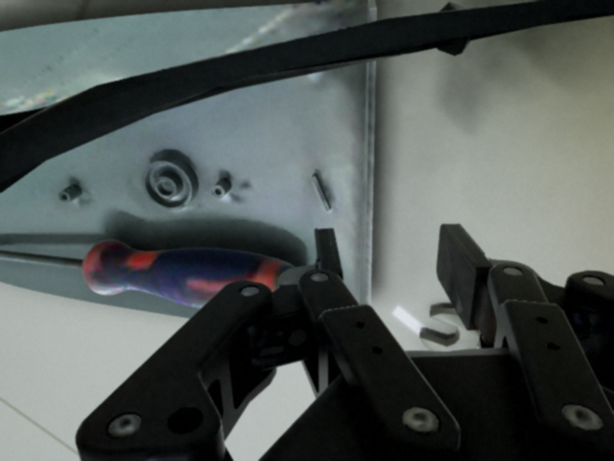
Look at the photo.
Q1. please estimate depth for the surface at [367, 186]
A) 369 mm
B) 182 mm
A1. B

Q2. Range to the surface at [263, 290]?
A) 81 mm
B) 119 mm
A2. B

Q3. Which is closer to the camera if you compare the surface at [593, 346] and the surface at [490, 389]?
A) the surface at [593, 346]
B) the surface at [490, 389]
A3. B

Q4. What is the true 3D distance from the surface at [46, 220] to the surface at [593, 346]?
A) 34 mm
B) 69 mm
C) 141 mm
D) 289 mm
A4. D

